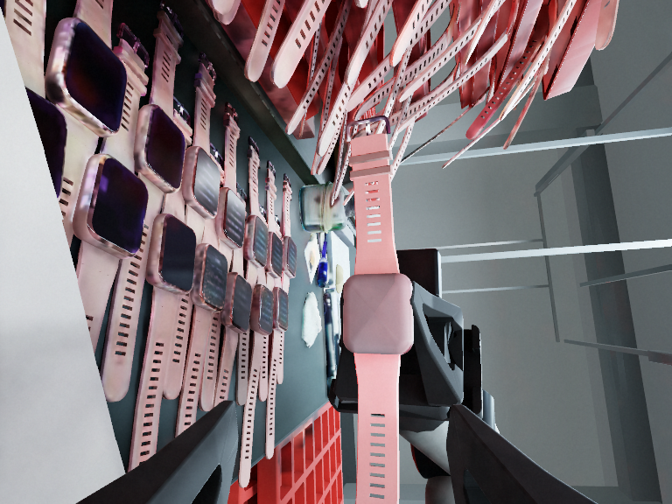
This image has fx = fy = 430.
Looking at the pink watch @ <378, 304> and the dark marker @ <331, 332>, the one further back is the dark marker.
Straight-line distance, the pink watch @ <378, 304> to the dark marker @ <331, 332>: 18.6 inches.
Pixel <439, 457> sits 12.9 inches from the camera.
